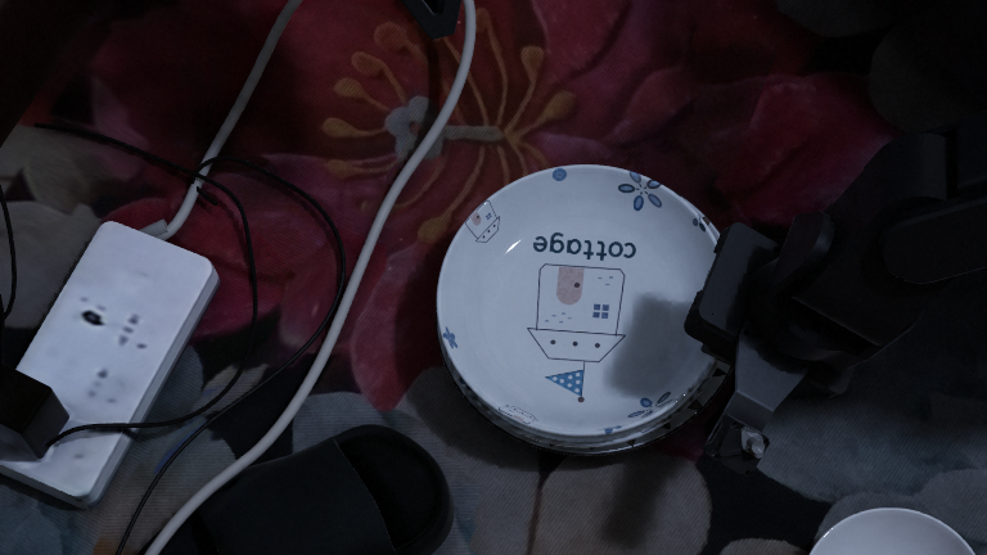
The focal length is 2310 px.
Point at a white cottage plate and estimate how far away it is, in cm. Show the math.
Location: (581, 258)
Endpoints: (575, 436), (578, 164)
Size in the image = √((578 - 575)² + (436 - 164)²) = 272 px
True size ≈ 17.9 cm
Distance = focal length × true size / size in the image = 2310 × 17.9 / 272 = 152.0 cm
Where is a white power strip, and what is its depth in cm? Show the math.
Location: (95, 375)
Endpoints: (59, 296), (176, 364)
Size in the image = √((176 - 59)² + (364 - 296)²) = 135 px
True size ≈ 8.9 cm
Distance = focal length × true size / size in the image = 2310 × 8.9 / 135 = 152.3 cm
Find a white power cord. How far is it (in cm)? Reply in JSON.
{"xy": [378, 225], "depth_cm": 153.6}
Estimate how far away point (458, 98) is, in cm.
152.9
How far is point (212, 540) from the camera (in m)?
1.443
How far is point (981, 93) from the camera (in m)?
1.493
